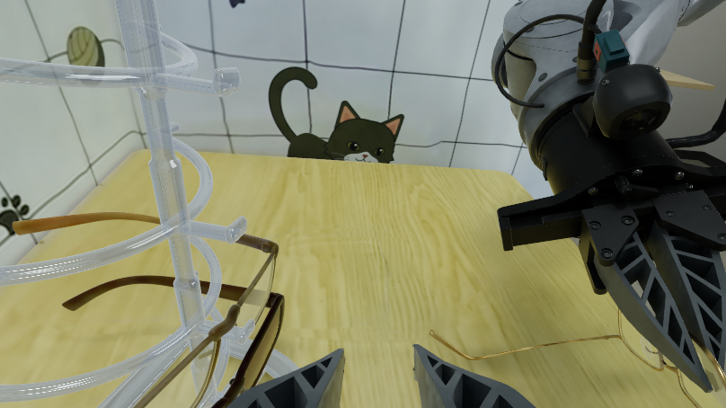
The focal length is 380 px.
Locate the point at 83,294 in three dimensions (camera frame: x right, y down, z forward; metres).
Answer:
(-0.190, 0.063, 0.274)

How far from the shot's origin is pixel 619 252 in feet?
0.580

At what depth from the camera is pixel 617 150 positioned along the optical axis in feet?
0.639

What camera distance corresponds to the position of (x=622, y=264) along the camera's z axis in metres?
0.190

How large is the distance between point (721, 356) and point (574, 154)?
118mm

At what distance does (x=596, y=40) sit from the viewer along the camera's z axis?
197mm

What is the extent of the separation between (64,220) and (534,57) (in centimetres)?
32.1

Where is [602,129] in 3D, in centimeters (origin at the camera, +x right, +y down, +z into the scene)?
(12.1, -3.7, 18.4)

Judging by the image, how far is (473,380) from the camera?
0.081 m

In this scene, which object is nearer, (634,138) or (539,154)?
(634,138)

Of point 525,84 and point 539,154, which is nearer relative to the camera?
point 539,154

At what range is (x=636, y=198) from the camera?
18.6 cm

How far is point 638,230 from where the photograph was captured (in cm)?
20.5

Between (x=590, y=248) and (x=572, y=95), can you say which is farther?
(x=572, y=95)

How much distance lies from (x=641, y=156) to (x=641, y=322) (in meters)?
0.082

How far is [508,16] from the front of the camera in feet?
0.982

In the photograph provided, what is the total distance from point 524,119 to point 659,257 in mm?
131
